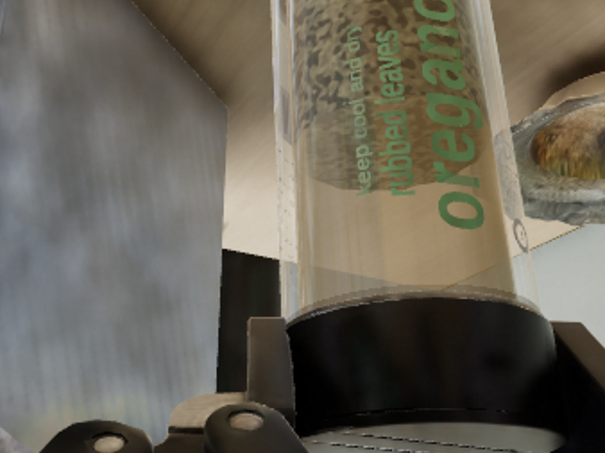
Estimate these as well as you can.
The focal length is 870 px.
Does the camera see the spot at pixel (332, 430) from a shorter distance than the small dish at pixel (573, 144)? Yes or no?
Yes
How far off is the spot at pixel (332, 430) from the small dish at pixel (573, 144)?
7.7 inches
Guess how far the spot at pixel (222, 423) is from the lens.
4.6 inches
The spice jar at pixel (344, 63) — depth?
6.5 inches
Compute the depth of the spot at pixel (498, 317) in camera coordinates.
5.6 inches
